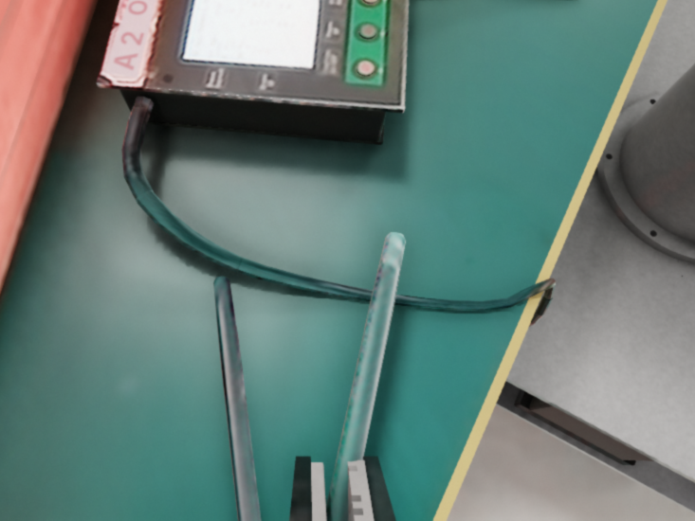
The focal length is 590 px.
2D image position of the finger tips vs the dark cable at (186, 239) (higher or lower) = lower
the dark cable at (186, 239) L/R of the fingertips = left
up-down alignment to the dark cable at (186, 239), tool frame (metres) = 0.05 up
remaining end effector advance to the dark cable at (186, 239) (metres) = 0.05
